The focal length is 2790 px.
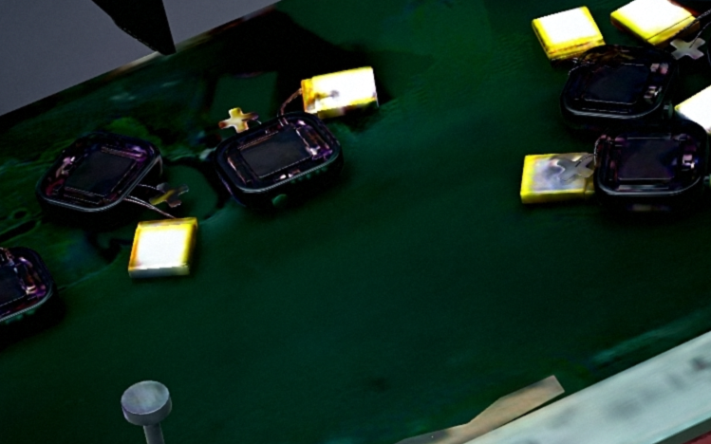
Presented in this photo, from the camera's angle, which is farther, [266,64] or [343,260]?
[266,64]

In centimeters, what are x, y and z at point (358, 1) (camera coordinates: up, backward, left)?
(9.3, -117.4, -0.1)

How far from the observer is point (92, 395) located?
39.86 inches

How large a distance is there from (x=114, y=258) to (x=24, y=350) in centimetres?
5.6

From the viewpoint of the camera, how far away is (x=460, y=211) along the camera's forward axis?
1.06 metres

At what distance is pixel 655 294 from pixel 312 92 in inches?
7.43

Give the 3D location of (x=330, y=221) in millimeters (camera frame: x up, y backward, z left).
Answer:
(0, -1066, 9)

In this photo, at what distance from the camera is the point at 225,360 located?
1015 millimetres

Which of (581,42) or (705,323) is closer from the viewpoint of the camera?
(705,323)

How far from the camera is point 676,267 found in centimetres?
101.3

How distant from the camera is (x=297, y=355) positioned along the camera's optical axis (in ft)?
3.32

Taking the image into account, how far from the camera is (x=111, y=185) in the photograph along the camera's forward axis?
1090 mm

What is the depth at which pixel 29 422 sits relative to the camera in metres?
1.01

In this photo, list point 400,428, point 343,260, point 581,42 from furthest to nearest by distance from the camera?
1. point 581,42
2. point 343,260
3. point 400,428

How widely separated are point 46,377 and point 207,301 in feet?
0.22

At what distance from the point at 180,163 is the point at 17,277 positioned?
0.09 metres

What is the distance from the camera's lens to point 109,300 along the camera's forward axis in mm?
1052

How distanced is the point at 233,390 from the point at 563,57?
21.1 centimetres

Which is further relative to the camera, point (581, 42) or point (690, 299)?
point (581, 42)

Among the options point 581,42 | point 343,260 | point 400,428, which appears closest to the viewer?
point 400,428

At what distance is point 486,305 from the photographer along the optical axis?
1.01 metres

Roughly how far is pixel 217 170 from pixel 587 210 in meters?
0.15

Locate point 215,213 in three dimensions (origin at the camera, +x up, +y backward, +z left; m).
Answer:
(0.003, -1.081, 0.054)
